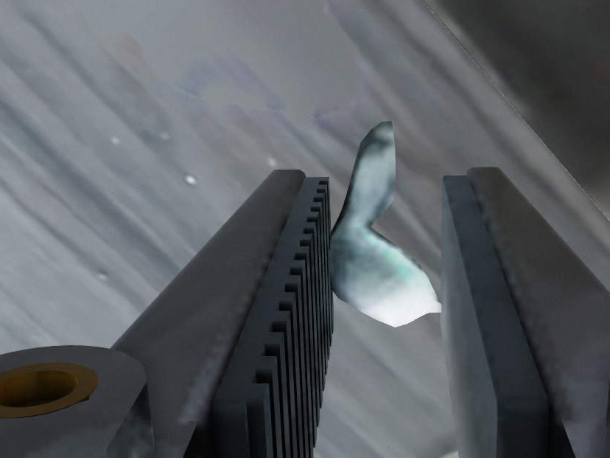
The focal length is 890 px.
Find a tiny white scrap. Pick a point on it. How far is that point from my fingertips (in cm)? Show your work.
Where the fingertips would meet: at (386, 257), depth ≈ 11.3 cm
Tiny white scrap: at (400, 280), depth ≈ 11.1 cm
Forward = object depth - fingertip depth = 11.1 - 11.3 = -0.2 cm
Right of the fingertips ≈ 0.2 cm
Down from the fingertips ≈ 0.3 cm
Straight-line distance = √(forward² + right² + down²) = √((-0.2)² + 0.2² + 0.3²) = 0.4 cm
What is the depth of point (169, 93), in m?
0.245
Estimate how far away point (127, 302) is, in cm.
26.9
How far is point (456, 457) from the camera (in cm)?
29.2
